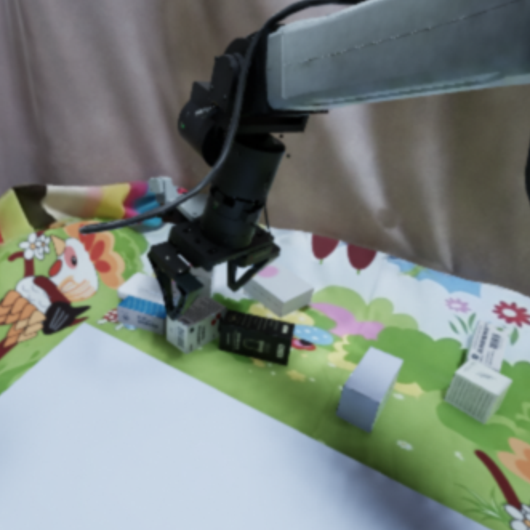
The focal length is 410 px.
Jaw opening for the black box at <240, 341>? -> 2.0 inches
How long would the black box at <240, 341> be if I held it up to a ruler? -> 3.2 inches
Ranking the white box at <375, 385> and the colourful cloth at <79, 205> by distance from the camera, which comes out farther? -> the colourful cloth
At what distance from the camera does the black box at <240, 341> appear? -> 18.8 inches
